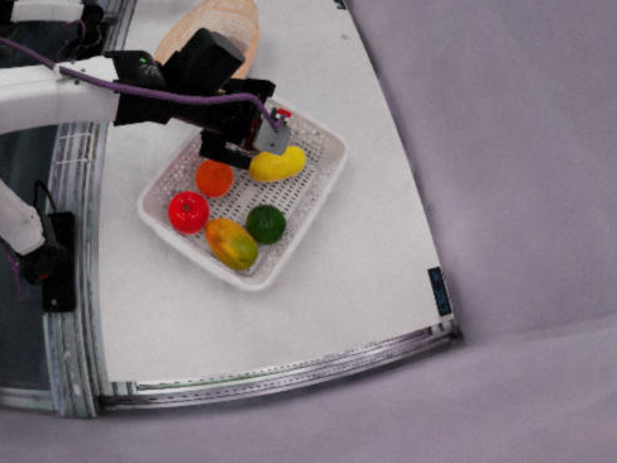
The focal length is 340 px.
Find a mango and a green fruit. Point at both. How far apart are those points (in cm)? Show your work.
Mango: pixel (228, 232), depth ≈ 55.3 cm
Green fruit: pixel (257, 223), depth ≈ 57.1 cm
Difference in the image plane ≈ 5.0 cm
Depth difference = 57.1 − 55.3 = 1.8 cm
Straight-line distance = √(difference in the image plane² + depth difference²) = √(5.0² + 1.8²) = 5.3 cm
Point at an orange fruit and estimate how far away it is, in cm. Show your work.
Position in the image: (219, 173)
Edges: (195, 173), (232, 185)
Size in pixels = √((232 − 195)² + (185 − 173)²) = 39 px
Physical size ≈ 7.3 cm
Distance = focal length × physical size ÷ size in pixels = 340 × 7.3 ÷ 39 = 63.6 cm
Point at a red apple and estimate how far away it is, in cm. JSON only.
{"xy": [195, 206], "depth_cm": 55.2}
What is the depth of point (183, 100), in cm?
29.8
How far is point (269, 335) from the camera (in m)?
0.56
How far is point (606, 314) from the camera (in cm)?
33.2
